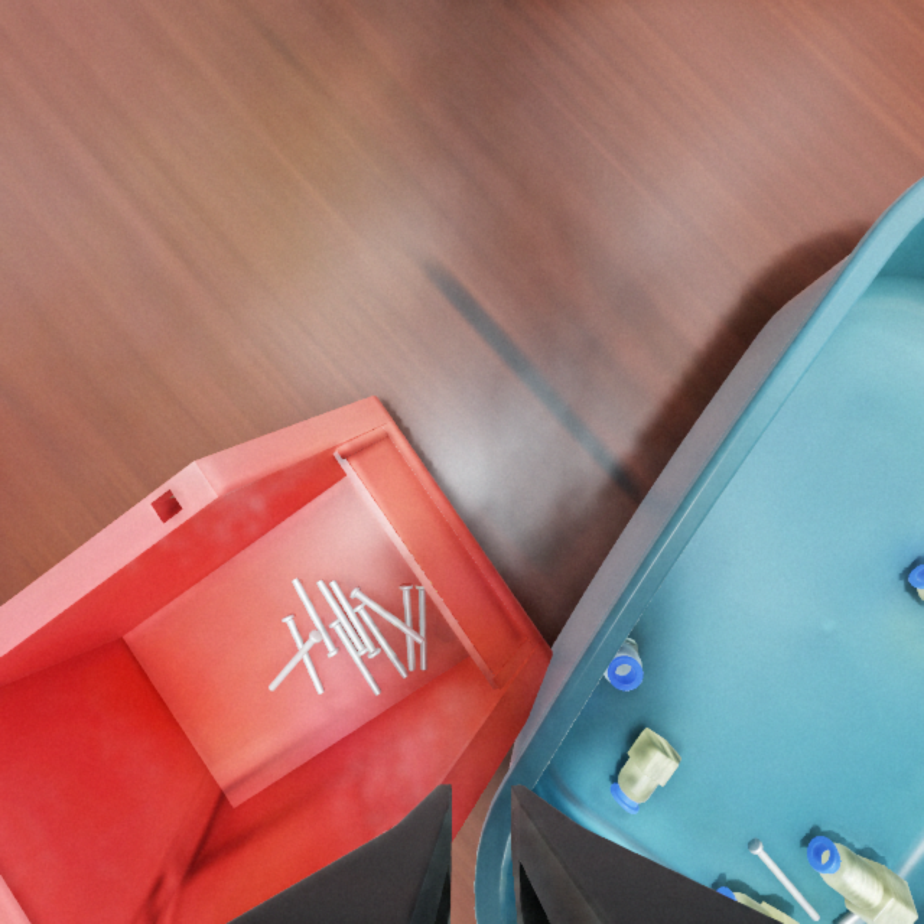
From the end effector fingertips to the cream connector @ 864,894 it is 143 mm.
Ignoring sideways offset, the point at 381,778 is ahead of the fingertips along the approach axis by 35 mm.
The end effector reaches the point at 859,875 with its fingertips after moving 121 mm to the right, 51 mm down and 50 mm forward.
